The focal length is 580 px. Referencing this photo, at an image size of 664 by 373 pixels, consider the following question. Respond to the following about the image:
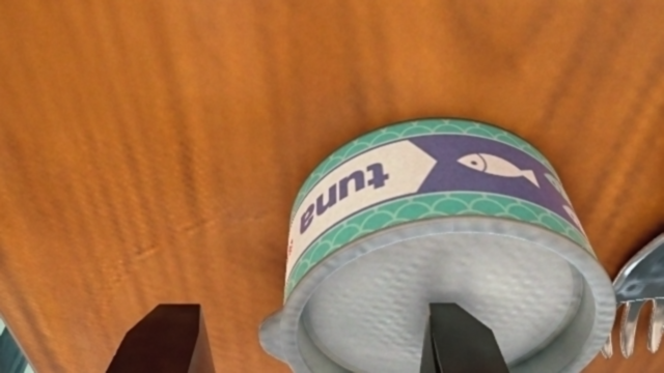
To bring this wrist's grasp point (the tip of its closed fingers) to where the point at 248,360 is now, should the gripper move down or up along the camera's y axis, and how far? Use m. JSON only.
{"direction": "down", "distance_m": 0.021}

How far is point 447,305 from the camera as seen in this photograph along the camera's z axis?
111mm

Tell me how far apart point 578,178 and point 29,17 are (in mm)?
116

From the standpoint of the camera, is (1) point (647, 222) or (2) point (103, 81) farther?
(1) point (647, 222)

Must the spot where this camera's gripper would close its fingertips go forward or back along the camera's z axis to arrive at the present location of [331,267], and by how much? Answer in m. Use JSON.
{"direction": "back", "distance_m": 0.017}

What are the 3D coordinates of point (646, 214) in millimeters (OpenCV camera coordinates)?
(74, 7, 136)

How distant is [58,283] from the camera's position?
0.497 feet

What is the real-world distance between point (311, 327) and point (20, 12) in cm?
8.3

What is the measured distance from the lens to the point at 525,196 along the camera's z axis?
0.10 m

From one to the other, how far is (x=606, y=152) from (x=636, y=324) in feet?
0.20

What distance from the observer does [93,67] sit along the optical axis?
0.11 metres

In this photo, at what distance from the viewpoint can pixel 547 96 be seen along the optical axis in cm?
11.5

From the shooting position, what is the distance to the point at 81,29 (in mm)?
105

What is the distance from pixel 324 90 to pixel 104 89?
4.3cm

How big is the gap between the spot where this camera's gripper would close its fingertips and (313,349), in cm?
0.9

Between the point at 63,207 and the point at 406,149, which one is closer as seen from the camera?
the point at 406,149

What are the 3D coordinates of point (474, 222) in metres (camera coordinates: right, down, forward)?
(0.023, 0.006, 0.094)

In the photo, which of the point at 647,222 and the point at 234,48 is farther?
the point at 647,222

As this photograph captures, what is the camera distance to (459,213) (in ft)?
0.31

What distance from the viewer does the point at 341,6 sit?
10.2 centimetres

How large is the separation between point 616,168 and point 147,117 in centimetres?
10.1

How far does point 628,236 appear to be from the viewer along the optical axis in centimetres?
14.1

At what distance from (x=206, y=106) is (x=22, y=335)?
0.10 m

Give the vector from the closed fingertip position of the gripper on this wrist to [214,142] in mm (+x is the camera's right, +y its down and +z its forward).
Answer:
(-22, -41, 3)

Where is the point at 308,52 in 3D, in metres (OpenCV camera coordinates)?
(-0.004, -0.025, 0.108)
